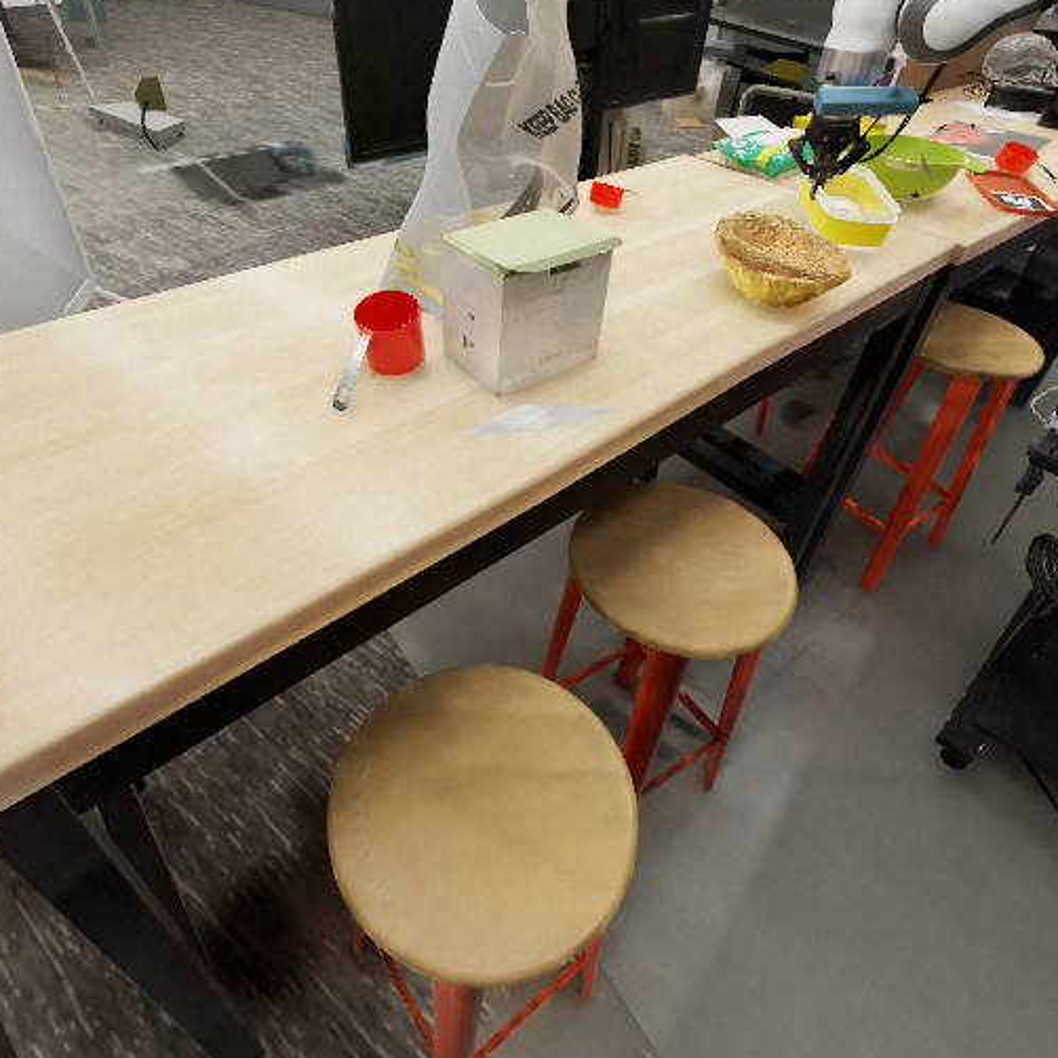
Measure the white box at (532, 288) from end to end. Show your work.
True size: about 19.6 cm
Endpoints: (530, 213), (536, 383)
Size in pixels = sqrt((536 - 530)^2 + (383 - 213)^2) = 170 px
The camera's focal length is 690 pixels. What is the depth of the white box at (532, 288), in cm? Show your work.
Distance from the camera = focal length * true size / size in pixels = 690 * 19.6 / 170 = 79.6 cm
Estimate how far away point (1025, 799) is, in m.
1.44
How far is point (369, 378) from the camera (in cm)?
81.2
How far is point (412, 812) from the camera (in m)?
0.75
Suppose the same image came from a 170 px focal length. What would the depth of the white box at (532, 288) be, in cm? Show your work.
Distance from the camera = focal length * true size / size in pixels = 170 * 19.6 / 170 = 19.6 cm
